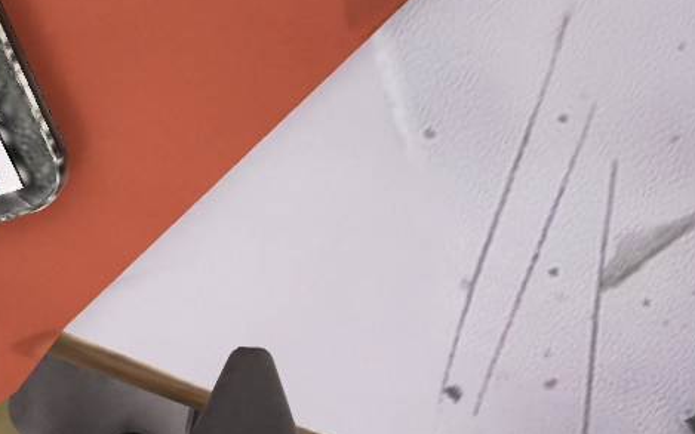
(1) Is the gap between the camera and pixel 252,366 smaller than 9 cm?
[A] Yes
[B] No
Solution: B
(2) What distance is pixel 270,374 from the camera at?
[A] 7.2 cm
[B] 4.3 cm
[C] 12.3 cm
Solution: C
(3) Estimate the camera's range to pixel 82,88.
[A] 37.6 cm
[B] 17.7 cm
[C] 170.4 cm
[D] 80.0 cm
Solution: B
(4) What's the camera depth reading for pixel 220,34?
[A] 8.6 cm
[B] 17.4 cm
[C] 35.2 cm
Solution: B
(5) How far does the camera sit from pixel 14,57?
[A] 27.8 cm
[B] 16.5 cm
[C] 46.7 cm
Solution: B
